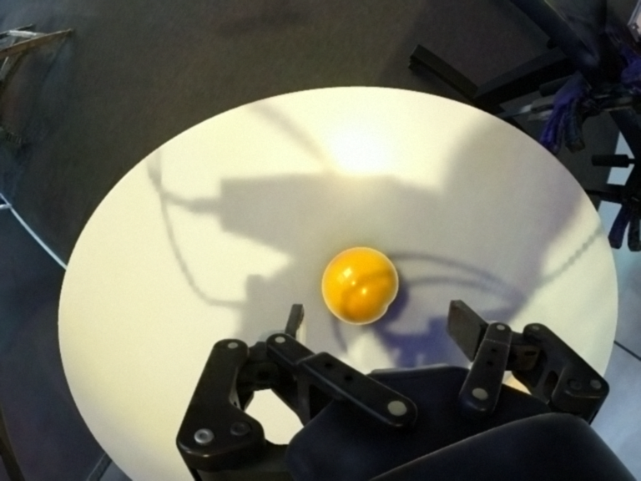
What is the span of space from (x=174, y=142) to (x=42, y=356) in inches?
42.58

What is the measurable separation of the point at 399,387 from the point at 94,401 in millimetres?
493

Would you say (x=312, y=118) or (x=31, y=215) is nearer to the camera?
(x=312, y=118)

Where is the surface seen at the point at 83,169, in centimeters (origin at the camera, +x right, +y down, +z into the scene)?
(-111.0, -33.0, 93.6)

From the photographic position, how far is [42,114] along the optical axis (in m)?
0.86

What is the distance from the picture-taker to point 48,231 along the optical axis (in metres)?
0.99

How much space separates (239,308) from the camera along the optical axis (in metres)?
0.25

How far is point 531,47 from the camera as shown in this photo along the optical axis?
0.81 m

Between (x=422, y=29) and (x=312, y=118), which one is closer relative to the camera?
(x=312, y=118)

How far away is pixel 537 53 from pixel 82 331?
178.1 cm

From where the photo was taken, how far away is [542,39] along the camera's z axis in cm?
79.7

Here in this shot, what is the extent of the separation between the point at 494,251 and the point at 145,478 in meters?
0.71

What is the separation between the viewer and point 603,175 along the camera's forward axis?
0.92m

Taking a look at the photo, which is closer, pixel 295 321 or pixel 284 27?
pixel 295 321

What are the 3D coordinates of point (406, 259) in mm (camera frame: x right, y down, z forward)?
(76, 17, 239)

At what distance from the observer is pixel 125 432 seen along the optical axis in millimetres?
302

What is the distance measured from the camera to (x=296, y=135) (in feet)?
0.72
